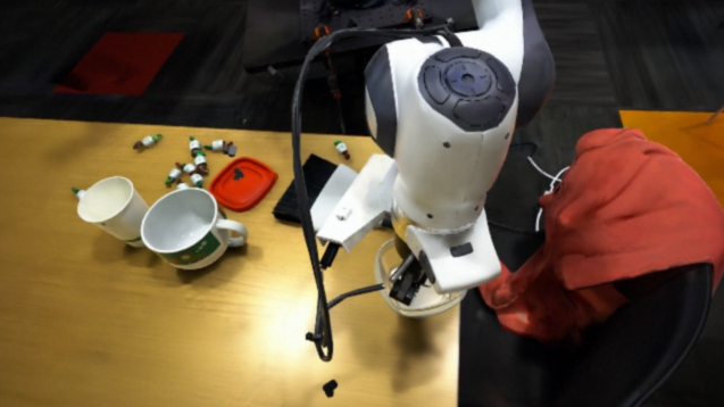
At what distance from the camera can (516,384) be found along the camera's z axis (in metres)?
0.714

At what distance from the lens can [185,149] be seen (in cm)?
79.1

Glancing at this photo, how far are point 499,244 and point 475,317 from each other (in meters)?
0.184

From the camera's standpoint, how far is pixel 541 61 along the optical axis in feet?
1.085

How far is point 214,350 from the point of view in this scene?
1.789 ft

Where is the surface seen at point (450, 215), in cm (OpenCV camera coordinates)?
(7.7, 1.0, 32.4)

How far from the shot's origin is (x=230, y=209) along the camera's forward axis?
68.5cm

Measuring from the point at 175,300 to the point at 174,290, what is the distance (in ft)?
0.062

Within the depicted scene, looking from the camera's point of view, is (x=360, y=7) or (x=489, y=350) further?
(x=360, y=7)

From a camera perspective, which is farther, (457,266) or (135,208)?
(135,208)

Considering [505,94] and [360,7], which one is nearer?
[505,94]

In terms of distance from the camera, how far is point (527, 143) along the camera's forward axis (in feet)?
5.288

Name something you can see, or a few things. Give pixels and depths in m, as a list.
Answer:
- coral cloth [550, 298]: 0.714 m
- white mug [182, 231]: 0.653 m
- white paper cup [110, 205]: 0.642 m

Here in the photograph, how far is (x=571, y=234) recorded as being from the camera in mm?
587

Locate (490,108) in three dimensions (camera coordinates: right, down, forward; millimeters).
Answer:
(85, -63, 248)

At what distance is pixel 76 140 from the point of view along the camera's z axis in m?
0.844

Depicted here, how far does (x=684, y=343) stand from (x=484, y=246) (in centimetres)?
28.5

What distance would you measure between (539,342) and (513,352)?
0.194 feet
